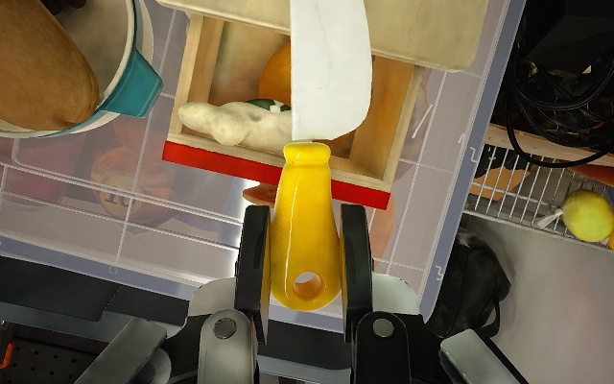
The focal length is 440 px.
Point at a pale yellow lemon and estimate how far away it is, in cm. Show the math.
Position in the image: (584, 214)
Opposite edges: (571, 232), (583, 189)
Span in pixels = √((583 - 571)² + (232 - 189)²) = 45 px
True span ≈ 6.8 cm
Depth = focal length · true span / span in pixels = 440 · 6.8 / 45 = 66.5 cm
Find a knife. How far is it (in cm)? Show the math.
Position in the image: (342, 108)
Opposite edges: (290, 70), (372, 69)
Span in pixels = √((372 - 290)² + (70 - 69)²) = 82 px
True span ≈ 2.6 cm
Depth = focal length · true span / span in pixels = 440 · 2.6 / 82 = 14.0 cm
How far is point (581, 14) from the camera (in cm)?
36.3
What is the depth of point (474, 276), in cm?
108.0
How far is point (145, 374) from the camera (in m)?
0.099
